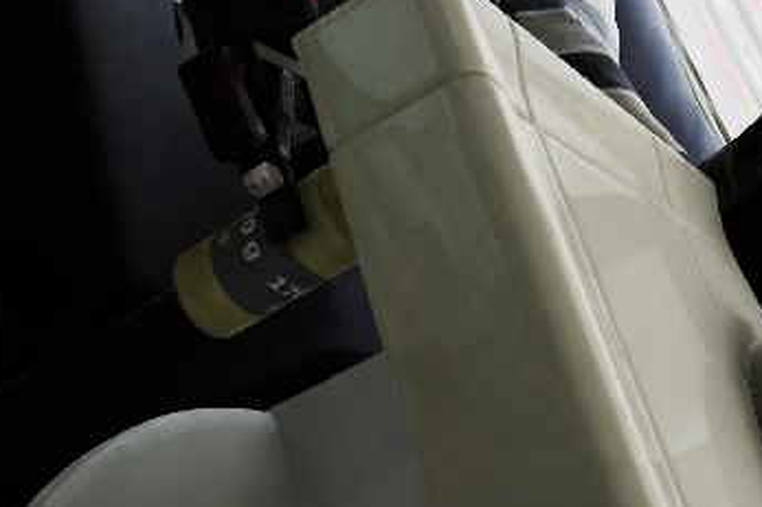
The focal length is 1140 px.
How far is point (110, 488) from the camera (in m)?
0.598
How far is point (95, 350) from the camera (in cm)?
100.5
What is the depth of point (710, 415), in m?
0.429
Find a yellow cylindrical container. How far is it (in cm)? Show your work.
Location: (255, 271)
Endpoints: (241, 217), (290, 300)
Span in the image = √((290 − 241)² + (300 − 217)²) = 96 px
Actual span ≈ 5.2 cm
Distance = focal length × actual span / span in the image = 1140 × 5.2 / 96 = 61.8 cm
